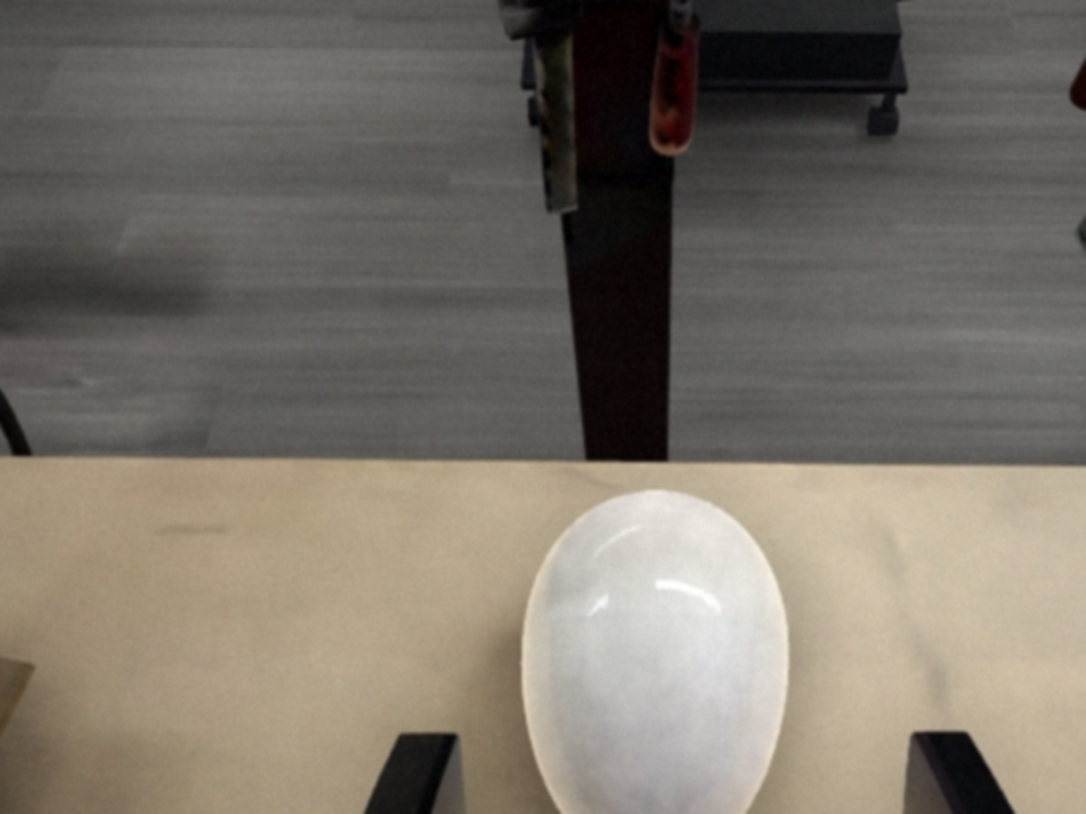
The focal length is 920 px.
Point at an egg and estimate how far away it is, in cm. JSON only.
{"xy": [659, 691], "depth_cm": 13.5}
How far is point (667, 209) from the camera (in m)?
0.64
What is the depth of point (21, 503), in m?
0.20
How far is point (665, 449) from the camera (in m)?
0.95
